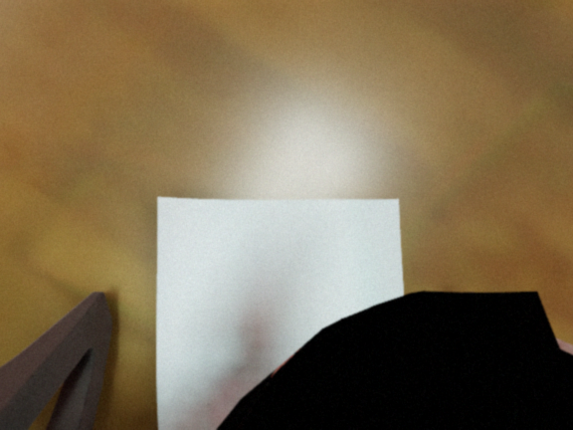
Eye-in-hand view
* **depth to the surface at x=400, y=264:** 14.8 cm
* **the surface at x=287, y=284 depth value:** 14.5 cm
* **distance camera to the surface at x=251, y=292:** 14.4 cm
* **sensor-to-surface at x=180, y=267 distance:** 13.9 cm
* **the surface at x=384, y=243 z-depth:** 15.0 cm
